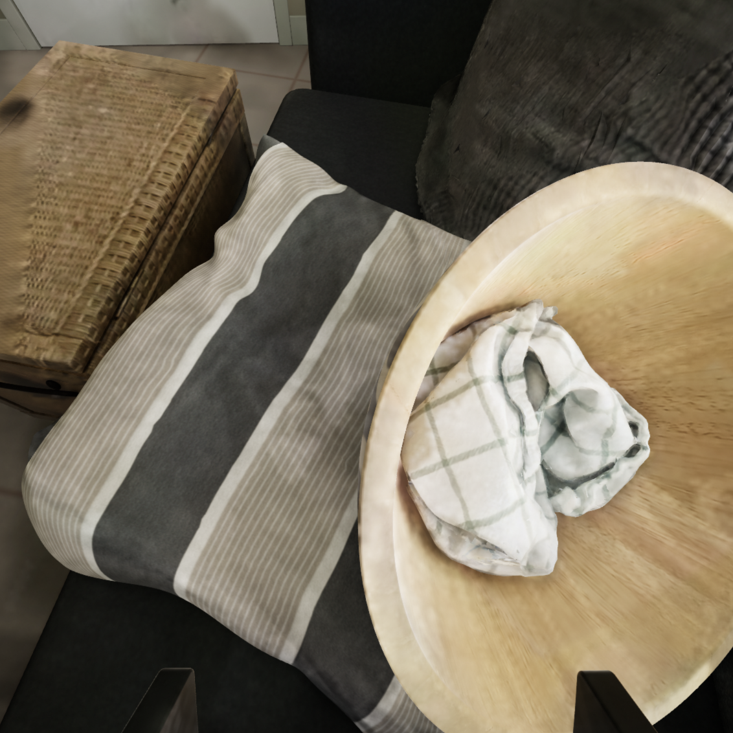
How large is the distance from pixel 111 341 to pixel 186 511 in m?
0.405

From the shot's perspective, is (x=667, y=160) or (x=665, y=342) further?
(x=667, y=160)

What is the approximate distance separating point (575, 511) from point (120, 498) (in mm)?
329

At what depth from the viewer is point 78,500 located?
0.275 m

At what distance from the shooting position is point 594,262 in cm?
24.3

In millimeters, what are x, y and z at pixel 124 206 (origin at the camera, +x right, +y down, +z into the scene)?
(-383, -253, 613)

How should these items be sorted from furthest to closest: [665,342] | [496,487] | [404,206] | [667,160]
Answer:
[404,206]
[667,160]
[665,342]
[496,487]

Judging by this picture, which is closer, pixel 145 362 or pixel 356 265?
pixel 145 362

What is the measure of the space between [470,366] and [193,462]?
204 mm

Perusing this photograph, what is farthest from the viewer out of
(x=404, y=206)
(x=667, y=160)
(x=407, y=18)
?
(x=407, y=18)

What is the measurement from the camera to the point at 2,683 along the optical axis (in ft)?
2.151

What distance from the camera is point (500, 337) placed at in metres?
0.256

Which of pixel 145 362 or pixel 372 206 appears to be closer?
pixel 145 362

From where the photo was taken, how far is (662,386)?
29.0cm

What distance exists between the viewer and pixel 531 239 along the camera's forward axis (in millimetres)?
182

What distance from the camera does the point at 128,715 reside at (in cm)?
31.0

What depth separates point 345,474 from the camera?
0.275 meters

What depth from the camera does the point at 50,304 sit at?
527 millimetres

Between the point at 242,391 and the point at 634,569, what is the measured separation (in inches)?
12.53

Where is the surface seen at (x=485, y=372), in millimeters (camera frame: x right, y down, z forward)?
(77, 4, 244)

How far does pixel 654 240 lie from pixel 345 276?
0.208m

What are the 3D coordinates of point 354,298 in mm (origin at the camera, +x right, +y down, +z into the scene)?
(-9, -56, 315)

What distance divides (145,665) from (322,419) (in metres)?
0.281
